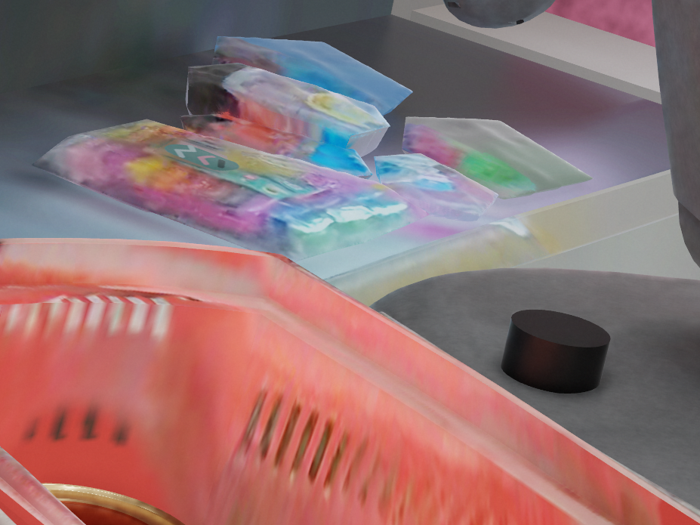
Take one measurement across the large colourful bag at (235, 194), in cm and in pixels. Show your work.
True size ~ 24.7 cm
Opposite edges: (55, 146), (384, 234)
Apparent size = sqrt((384 - 55)**2 + (234 - 146)**2) = 341 px
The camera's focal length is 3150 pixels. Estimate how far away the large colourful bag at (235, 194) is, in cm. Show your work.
Depth = focal length * true size / apparent size = 3150 * 24.7 / 341 = 228.2 cm
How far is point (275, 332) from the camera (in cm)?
177.9
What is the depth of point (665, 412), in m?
1.832
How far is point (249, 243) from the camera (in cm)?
217.9
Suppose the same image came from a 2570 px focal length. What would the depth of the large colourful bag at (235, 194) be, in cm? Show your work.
Depth = focal length * true size / apparent size = 2570 * 24.7 / 341 = 186.2 cm
